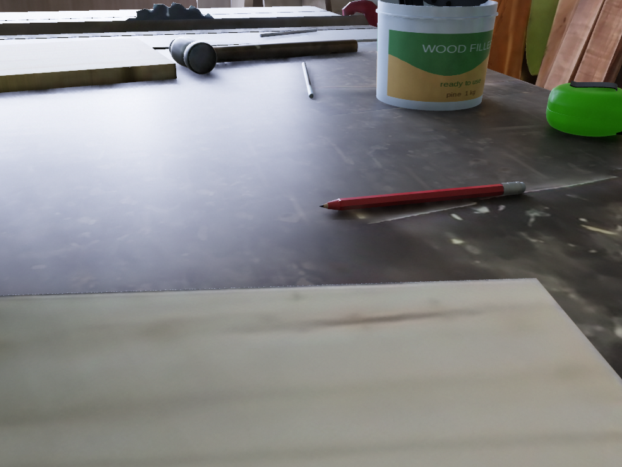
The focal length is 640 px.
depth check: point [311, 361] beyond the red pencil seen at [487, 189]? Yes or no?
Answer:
no
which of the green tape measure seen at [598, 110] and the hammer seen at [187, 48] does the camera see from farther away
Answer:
The hammer.
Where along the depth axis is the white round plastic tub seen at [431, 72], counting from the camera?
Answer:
Somewhere near 56.4 centimeters.
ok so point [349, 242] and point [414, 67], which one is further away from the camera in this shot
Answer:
Point [414, 67] is the farther one.
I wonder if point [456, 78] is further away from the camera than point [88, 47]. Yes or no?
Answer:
no
